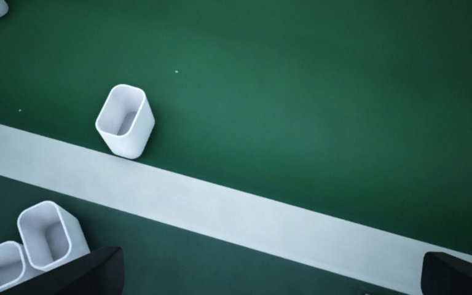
1. Q: lateral offset of the long flat rail located at (292, 227) from the end effector's fingertips.
Right: 2.9 centimeters.
2. Q: lateral offset of the surface at (448, 110) from the end effector's fingertips.
Right: 16.6 centimeters.
3. Q: lateral offset of the surface at (126, 261) from the end effector's fingertips.
Left: 9.3 centimeters.
4. Q: lateral offset of the surface at (120, 3) from the end effector's fingertips.
Left: 12.7 centimeters.
